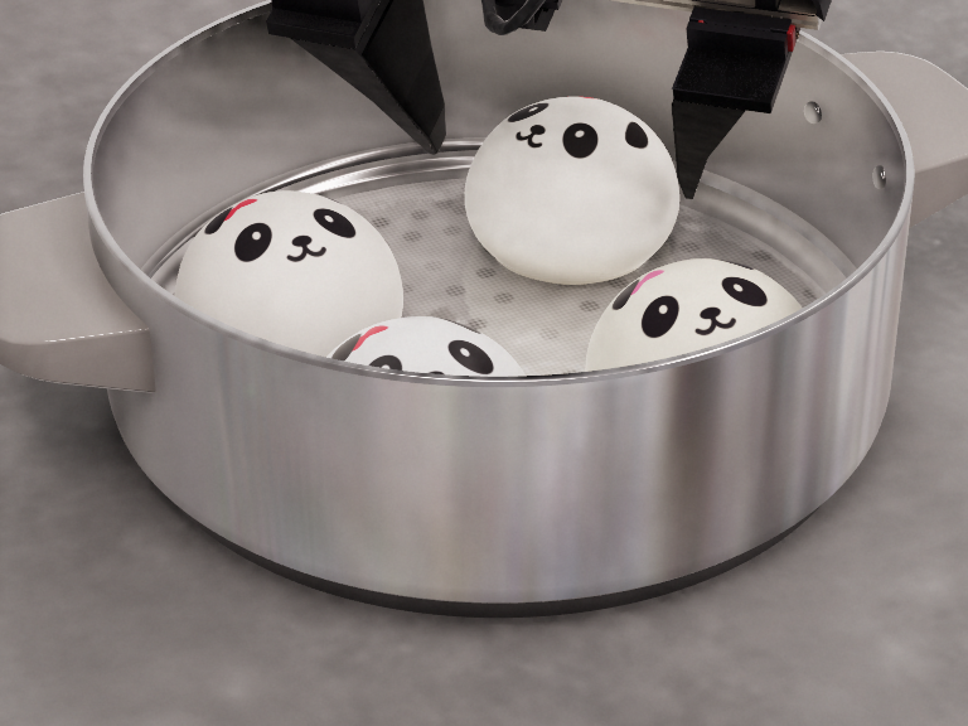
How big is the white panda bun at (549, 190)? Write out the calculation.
Physical size ≈ 6.9 cm
Edges: (465, 190), (679, 190)
Apparent size = 679 − 465 = 214 px
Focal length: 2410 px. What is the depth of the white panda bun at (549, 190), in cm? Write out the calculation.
Depth = focal length × physical size / apparent size = 2410 × 6.9 / 214 = 77.7 cm
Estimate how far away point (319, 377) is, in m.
0.610
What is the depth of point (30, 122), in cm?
87.9
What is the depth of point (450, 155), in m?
0.830
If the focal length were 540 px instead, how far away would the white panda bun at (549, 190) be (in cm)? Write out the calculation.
Depth = focal length × physical size / apparent size = 540 × 6.9 / 214 = 17.4 cm
